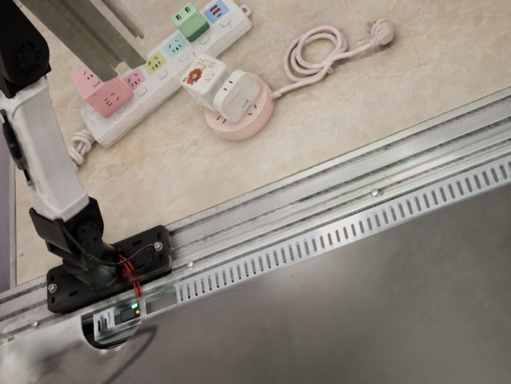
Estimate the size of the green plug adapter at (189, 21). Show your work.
True span ≈ 5.1 cm
Edge pixels: (180, 10), (201, 35)
Span in pixels = sqrt((201 - 180)^2 + (35 - 10)^2) = 33 px
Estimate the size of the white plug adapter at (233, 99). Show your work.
True span ≈ 6.8 cm
Edge pixels: (222, 115), (251, 76)
Span in pixels = sqrt((251 - 222)^2 + (115 - 76)^2) = 49 px
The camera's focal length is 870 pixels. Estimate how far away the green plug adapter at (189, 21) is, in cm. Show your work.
Distance from the camera = focal length * true span / span in pixels = 870 * 5.1 / 33 = 134.5 cm
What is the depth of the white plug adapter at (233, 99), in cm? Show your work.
Distance from the camera = focal length * true span / span in pixels = 870 * 6.8 / 49 = 120.7 cm
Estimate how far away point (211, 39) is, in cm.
133.9
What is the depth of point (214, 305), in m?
1.152
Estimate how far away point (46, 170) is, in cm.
107.4
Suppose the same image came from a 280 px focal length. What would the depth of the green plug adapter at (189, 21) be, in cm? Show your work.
Distance from the camera = focal length * true span / span in pixels = 280 * 5.1 / 33 = 43.3 cm
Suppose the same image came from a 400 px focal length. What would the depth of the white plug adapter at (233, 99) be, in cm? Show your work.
Distance from the camera = focal length * true span / span in pixels = 400 * 6.8 / 49 = 55.5 cm
